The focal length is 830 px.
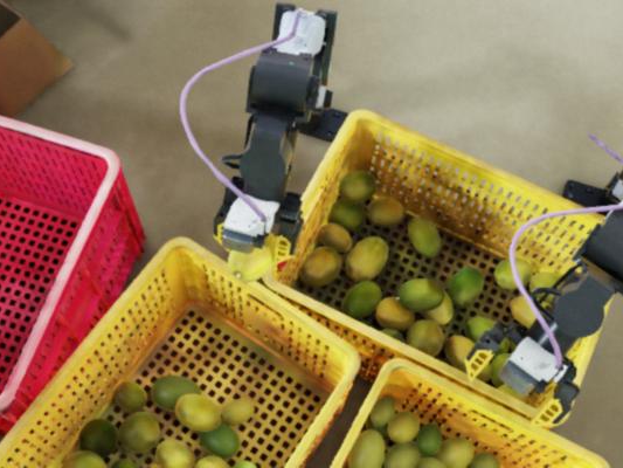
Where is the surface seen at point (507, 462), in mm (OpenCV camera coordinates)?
(321, 374, 1353)

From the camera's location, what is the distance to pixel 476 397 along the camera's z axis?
1174 mm

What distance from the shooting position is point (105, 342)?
4.023ft

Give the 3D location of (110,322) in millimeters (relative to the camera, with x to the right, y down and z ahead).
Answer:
(-292, 128, 1197)

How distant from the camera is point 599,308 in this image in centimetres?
95.4

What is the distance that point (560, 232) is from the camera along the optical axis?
1.377 meters

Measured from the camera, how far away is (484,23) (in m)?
1.763

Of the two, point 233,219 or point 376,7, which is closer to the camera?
point 233,219

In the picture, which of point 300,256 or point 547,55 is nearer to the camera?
point 300,256

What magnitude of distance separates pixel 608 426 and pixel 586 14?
0.884 meters

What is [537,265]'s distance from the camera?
1509mm

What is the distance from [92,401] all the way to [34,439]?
14.7 centimetres

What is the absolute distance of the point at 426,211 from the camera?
1533 millimetres

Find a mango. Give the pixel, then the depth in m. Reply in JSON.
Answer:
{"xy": [364, 185], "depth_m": 1.479}

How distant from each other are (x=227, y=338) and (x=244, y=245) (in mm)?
469

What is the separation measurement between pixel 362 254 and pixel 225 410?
0.361 metres

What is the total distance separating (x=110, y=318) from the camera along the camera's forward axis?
1197mm

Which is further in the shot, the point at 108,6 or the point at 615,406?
the point at 108,6
